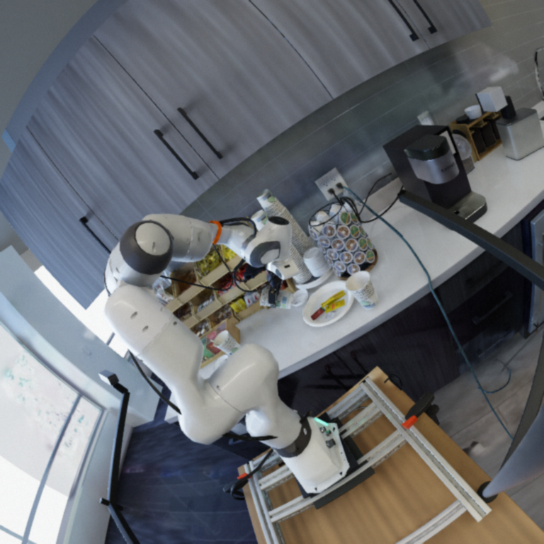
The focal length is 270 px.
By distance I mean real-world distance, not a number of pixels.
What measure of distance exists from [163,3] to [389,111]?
1.04 m

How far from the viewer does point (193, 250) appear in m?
0.59

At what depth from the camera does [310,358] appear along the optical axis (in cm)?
86.7

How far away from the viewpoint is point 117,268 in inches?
16.80

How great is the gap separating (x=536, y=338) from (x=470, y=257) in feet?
3.02

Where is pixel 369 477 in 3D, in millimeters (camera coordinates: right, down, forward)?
(246, 520, 497)

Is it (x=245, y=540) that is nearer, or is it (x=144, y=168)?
(x=144, y=168)

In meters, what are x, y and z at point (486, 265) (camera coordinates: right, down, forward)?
(0.773, -0.022, 0.735)

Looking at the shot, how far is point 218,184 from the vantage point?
1162 millimetres

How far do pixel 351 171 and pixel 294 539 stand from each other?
55.63 inches

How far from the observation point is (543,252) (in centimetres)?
61.4

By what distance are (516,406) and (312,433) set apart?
1.15 metres

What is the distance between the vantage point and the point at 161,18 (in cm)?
51.9

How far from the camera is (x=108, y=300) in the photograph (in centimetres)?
40.2

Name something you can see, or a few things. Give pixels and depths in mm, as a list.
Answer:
- drawer (453, 287): 770 mm
- silver rectangular container (527, 141): 685 mm
- coffee pod holder (351, 254): 929 mm

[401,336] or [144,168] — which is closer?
[144,168]

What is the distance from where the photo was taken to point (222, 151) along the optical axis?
76.9 cm

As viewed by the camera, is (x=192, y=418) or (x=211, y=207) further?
(x=211, y=207)
